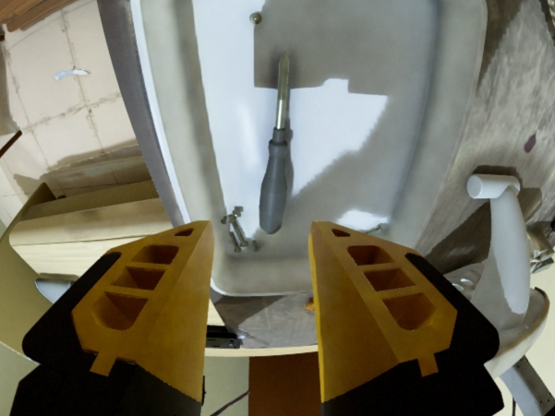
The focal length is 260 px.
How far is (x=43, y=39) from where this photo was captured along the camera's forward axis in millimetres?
588

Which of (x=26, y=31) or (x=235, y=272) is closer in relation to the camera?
(x=235, y=272)

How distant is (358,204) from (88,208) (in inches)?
42.02

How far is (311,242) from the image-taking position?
0.302ft

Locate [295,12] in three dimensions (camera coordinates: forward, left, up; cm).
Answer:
(10.6, -1.1, 10.1)

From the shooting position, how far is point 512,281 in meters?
0.156

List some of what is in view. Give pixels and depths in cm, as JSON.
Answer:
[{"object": "dark grey screwdriver", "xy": [278, 189], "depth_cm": 16.4}]

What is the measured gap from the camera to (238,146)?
16.1cm

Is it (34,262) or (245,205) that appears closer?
(245,205)

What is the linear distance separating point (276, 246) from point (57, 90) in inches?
49.58

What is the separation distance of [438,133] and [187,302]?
0.167 metres

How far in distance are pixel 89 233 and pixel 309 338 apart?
0.780m

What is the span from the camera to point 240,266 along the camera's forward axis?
0.234 m

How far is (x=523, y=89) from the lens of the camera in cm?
13.0

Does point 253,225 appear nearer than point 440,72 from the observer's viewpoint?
No

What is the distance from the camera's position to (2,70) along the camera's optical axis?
59.6 cm

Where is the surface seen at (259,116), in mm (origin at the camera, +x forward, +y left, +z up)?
(148, 11, 55)

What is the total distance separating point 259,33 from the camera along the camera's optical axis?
114 millimetres
